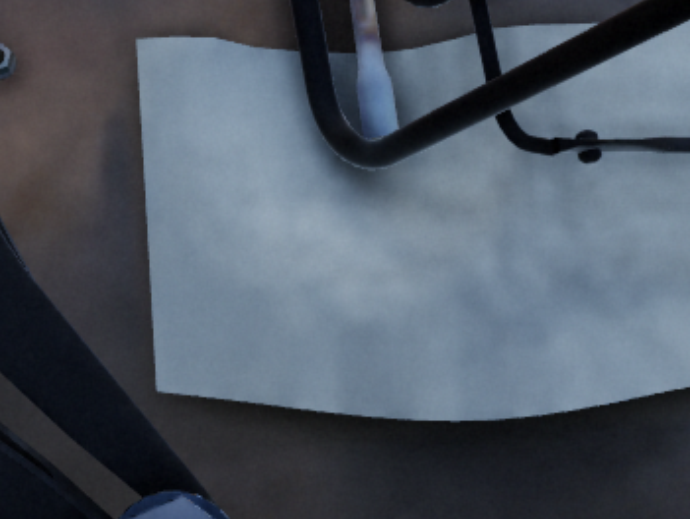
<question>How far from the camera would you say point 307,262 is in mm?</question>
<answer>478 mm</answer>
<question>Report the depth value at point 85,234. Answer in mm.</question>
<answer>493 mm</answer>
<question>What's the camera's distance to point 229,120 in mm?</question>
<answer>502 mm</answer>
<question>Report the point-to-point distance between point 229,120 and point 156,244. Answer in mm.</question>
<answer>50 mm</answer>
